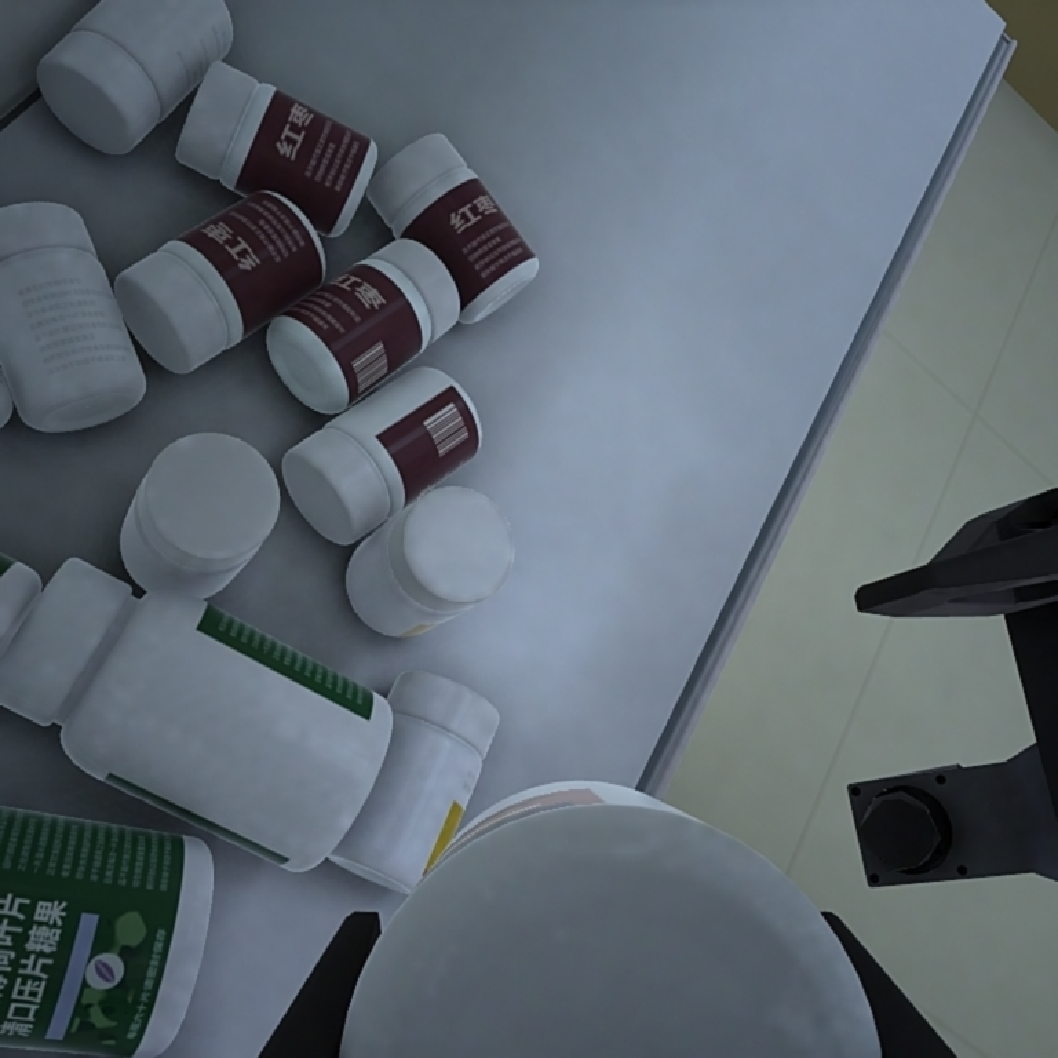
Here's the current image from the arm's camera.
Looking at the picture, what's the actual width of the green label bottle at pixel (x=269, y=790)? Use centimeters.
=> Around 4.8 cm across.
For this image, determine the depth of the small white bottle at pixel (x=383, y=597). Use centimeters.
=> Its depth is about 30.3 cm.
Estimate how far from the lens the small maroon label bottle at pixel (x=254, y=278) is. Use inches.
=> It's roughly 12.1 in from the lens.
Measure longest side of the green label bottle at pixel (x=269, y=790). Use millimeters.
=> It's 72 mm long.
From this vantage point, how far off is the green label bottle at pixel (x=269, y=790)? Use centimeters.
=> Around 26.0 cm.
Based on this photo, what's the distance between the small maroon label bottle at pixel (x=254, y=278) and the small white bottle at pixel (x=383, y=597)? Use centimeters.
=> Looks like 9.6 cm.
